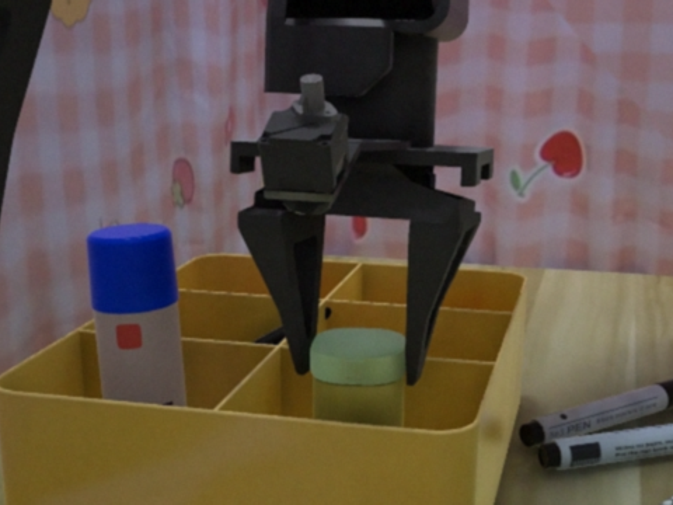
How far off is pixel (467, 494) from whoever took this picture?
Options: 0.427 m | 0.713 m
Answer:
0.427 m
How far is pixel (424, 375) from where the picture was taken?
Options: 0.281 m | 0.504 m | 0.905 m
Answer:
0.504 m
What's the camera's distance to pixel (509, 406)?
Options: 0.576 m | 0.306 m
Answer:
0.576 m
For this image, determine the depth of pixel (340, 453).
Options: 0.427 m | 0.201 m
Answer:
0.427 m
how far between pixel (419, 49) and pixel (555, 408)
Options: 0.305 m | 0.152 m
Answer:
0.305 m
Give the depth of pixel (555, 408) relative to the camera.
Options: 0.656 m | 1.317 m
Answer:
0.656 m
